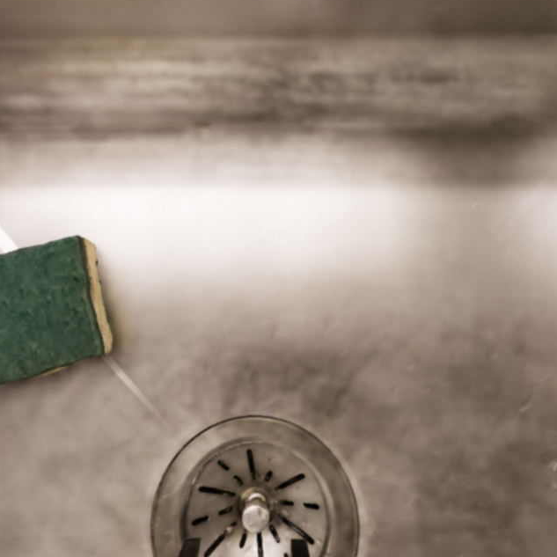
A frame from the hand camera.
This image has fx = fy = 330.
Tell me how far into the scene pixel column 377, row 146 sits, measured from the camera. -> 21.3 centimeters
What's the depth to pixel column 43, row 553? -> 16.6 centimeters
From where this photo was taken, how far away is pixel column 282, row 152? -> 21.0 centimeters
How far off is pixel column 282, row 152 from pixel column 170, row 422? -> 17.8 centimeters
